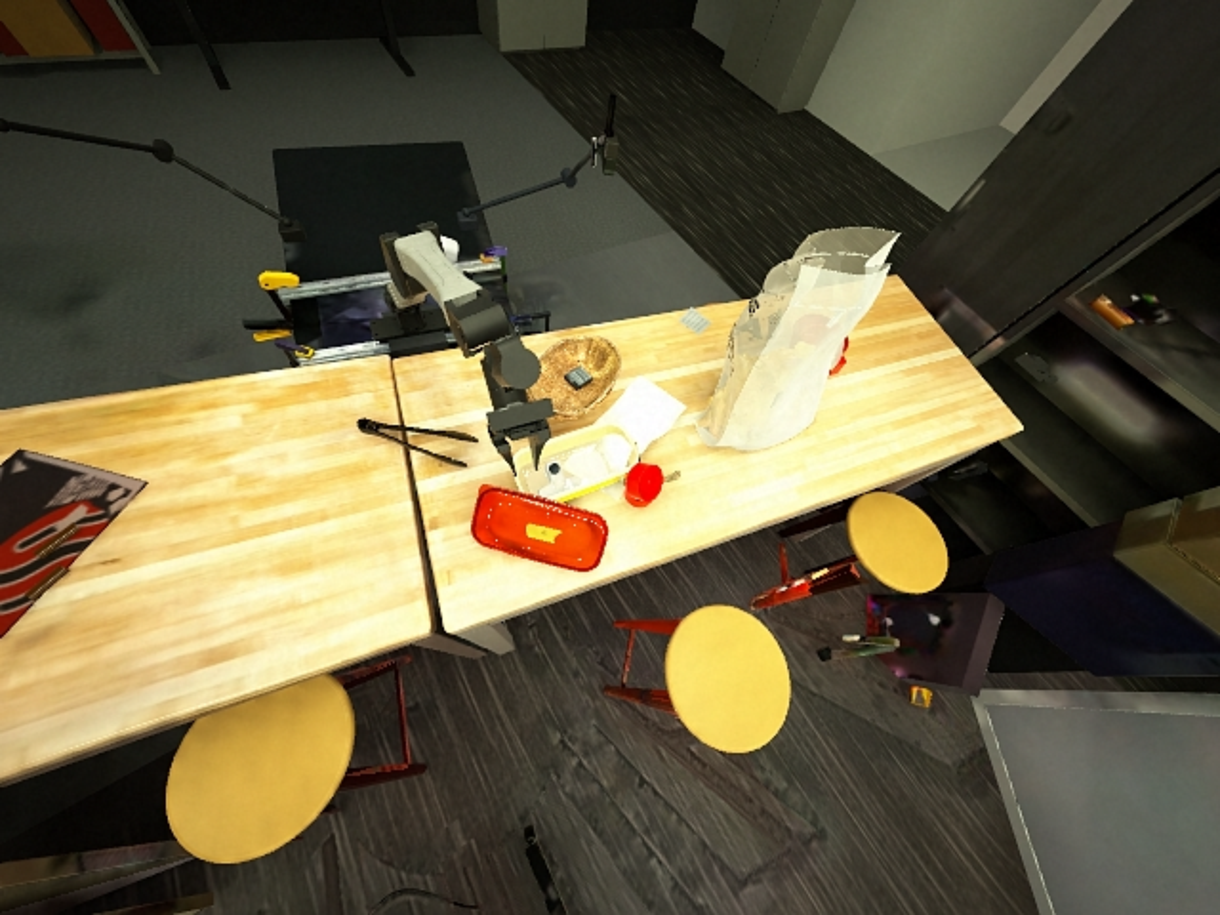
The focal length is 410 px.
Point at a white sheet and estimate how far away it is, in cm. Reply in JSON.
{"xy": [645, 408], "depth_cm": 93.4}
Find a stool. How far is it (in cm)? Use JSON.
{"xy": [244, 767], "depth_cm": 78.5}
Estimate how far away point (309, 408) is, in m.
0.81
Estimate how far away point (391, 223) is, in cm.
136.7
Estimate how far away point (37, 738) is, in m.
0.54
